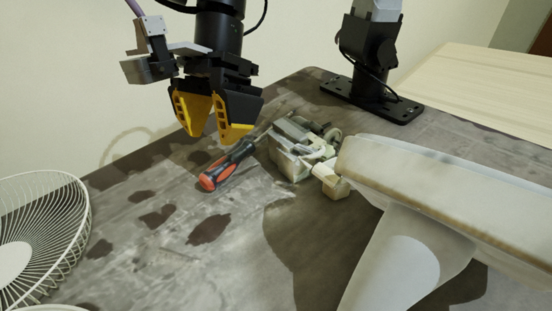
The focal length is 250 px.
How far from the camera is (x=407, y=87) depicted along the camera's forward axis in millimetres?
1135

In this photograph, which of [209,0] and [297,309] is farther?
[209,0]

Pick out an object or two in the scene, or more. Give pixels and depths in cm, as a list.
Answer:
- cream wire fan guard (8,262): 29.7 cm
- white plastic fan housing (426,242): 14.9 cm
- fan motor assembly (284,141): 33.8 cm

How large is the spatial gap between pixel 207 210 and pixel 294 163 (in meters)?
0.132

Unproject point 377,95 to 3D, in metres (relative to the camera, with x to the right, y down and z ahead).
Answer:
(0.187, -0.110, 0.457)

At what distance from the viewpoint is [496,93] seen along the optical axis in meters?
1.033

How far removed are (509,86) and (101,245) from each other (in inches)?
58.69

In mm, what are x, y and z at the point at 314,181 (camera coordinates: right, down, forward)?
(54, 37, 351)

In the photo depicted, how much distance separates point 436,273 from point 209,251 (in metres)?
0.226

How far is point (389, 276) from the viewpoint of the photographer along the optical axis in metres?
0.159

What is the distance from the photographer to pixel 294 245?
0.932ft

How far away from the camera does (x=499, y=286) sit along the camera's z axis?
235 mm

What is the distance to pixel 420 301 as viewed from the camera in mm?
232

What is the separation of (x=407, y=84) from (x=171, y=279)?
1.235 meters

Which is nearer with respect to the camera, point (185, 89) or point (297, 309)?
point (297, 309)

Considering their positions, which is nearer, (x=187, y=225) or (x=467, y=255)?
(x=467, y=255)

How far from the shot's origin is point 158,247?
29.9 centimetres

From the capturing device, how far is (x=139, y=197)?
360 millimetres
